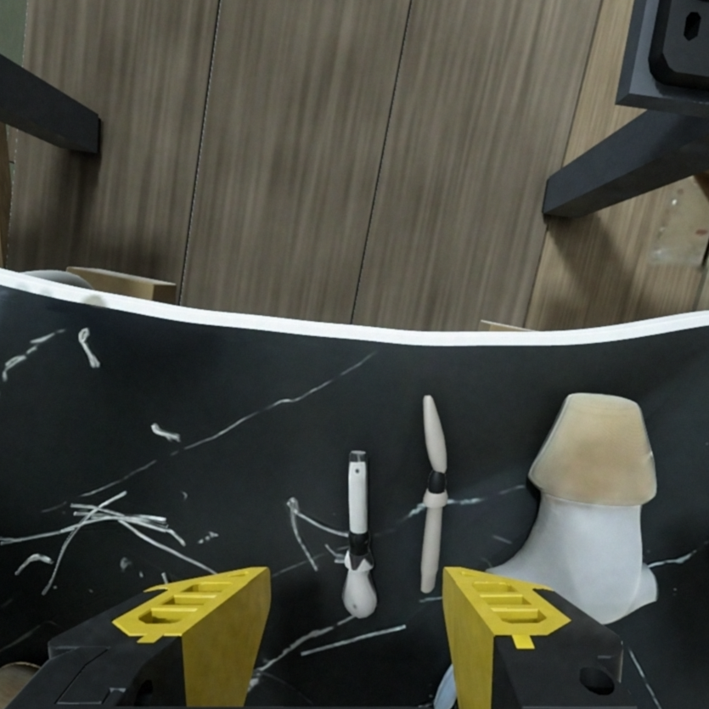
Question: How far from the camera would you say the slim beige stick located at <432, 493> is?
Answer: Roughly 20.9 cm

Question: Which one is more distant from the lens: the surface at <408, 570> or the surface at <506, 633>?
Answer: The surface at <408, 570>

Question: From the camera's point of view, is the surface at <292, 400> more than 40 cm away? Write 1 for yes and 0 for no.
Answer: 0

